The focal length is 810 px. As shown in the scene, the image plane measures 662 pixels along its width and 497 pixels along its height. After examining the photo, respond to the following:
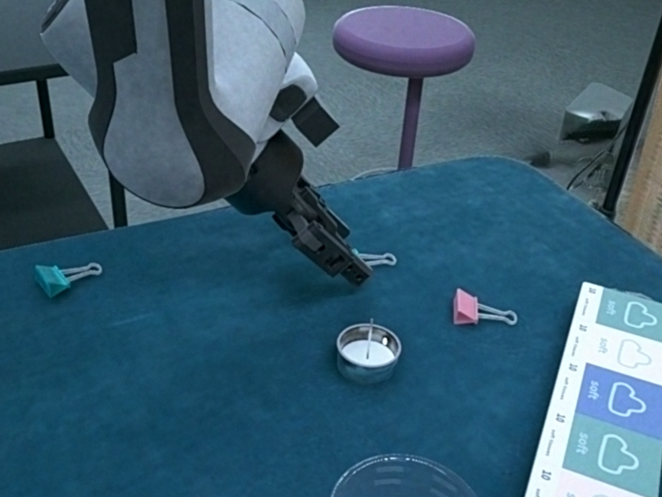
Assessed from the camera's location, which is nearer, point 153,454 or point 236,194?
point 153,454

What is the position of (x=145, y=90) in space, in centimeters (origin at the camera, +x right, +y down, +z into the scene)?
(-9.8, -8.4, 42.4)

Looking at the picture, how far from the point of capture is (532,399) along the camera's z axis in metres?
0.633

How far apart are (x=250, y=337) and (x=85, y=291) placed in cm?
15.8

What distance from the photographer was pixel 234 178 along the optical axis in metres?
0.478

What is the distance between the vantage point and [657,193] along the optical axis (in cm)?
135.7

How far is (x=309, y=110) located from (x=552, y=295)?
0.299 m

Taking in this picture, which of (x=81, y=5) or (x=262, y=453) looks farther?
(x=262, y=453)

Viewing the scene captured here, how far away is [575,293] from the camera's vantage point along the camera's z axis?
0.750 m

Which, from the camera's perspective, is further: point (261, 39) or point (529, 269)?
point (529, 269)

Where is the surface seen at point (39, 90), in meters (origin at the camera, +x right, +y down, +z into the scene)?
(-0.582, -0.315, 1.589)

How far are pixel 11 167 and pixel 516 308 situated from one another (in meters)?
1.155

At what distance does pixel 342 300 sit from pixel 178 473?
23.0 cm

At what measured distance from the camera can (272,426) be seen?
591mm

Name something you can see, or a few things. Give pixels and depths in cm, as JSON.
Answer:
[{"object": "pink binder clip", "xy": [469, 311], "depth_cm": 70.3}, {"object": "teal binder clip", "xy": [52, 287], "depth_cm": 70.5}, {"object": "stool", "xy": [412, 43], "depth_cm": 159.4}, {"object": "round silver metal container", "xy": [356, 357], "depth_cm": 64.9}]

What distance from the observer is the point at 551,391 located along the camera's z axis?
64.1 centimetres

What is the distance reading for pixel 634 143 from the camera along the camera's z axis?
1.247m

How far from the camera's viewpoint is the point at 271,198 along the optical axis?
2.114 feet
